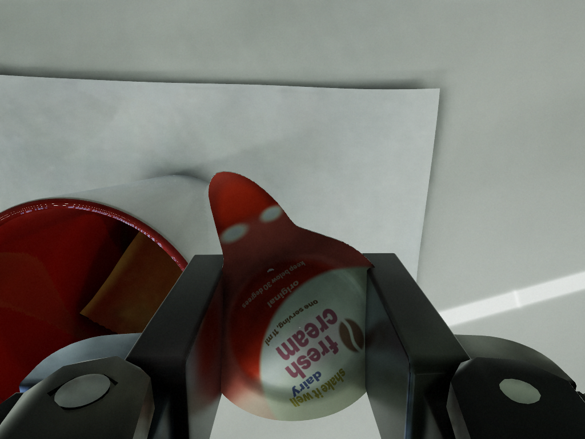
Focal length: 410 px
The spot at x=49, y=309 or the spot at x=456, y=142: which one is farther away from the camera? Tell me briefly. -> The spot at x=456, y=142, I'd say.
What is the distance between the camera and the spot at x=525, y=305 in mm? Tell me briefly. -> It's roughly 245 mm from the lens.
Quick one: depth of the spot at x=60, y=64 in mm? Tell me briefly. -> That's 228 mm.
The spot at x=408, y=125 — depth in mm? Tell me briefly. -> Close to 216 mm.
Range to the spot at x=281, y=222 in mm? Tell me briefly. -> Its depth is about 72 mm.
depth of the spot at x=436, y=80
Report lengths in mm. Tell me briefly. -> 220 mm or so.
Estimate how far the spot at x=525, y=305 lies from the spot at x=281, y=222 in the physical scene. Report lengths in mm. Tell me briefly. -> About 230 mm, straight-line.
